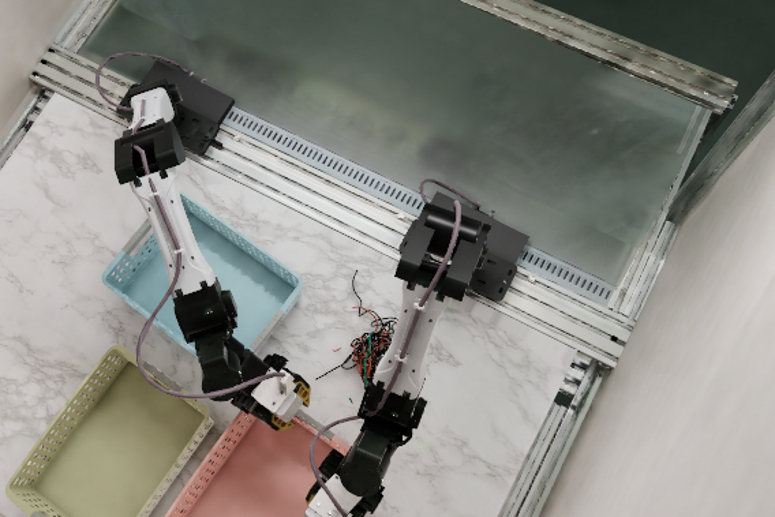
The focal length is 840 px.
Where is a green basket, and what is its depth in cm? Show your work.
Position in the image: (124, 414)
Opposite edges: (54, 417), (162, 495)
Size in pixels = √((162 − 54)² + (495 − 417)²) = 133 px
Actual size ≈ 21.8 cm
Depth = focal length × actual size / size in pixels = 840 × 21.8 / 133 = 137.7 cm
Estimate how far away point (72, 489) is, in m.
1.426
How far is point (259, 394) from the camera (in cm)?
126.8
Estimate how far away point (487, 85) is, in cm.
158.5
